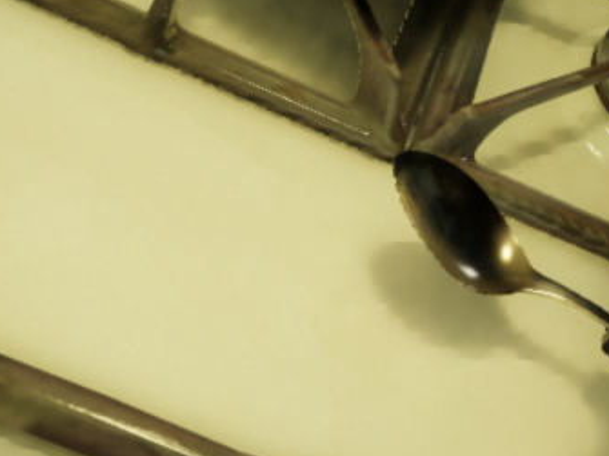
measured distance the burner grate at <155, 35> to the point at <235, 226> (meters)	0.086
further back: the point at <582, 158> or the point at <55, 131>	point at <582, 158>
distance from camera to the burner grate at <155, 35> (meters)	0.430
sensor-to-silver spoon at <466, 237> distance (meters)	0.378
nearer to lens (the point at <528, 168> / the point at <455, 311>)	point at <455, 311>
